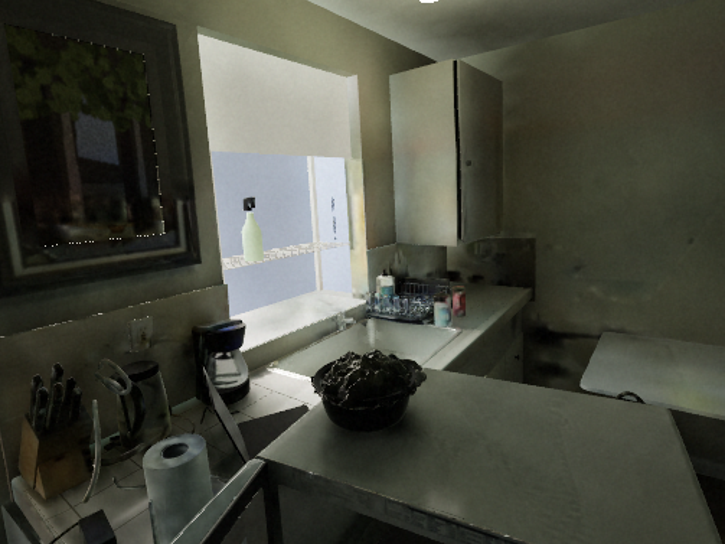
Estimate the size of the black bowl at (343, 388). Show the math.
True size ≈ 17.3 cm
Edge pixels: (327, 413), (416, 363)
Apparent size = √((416 - 327)² + (413 - 363)²) = 102 px
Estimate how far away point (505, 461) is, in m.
0.535
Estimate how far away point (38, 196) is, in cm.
104.4
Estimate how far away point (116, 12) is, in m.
1.158
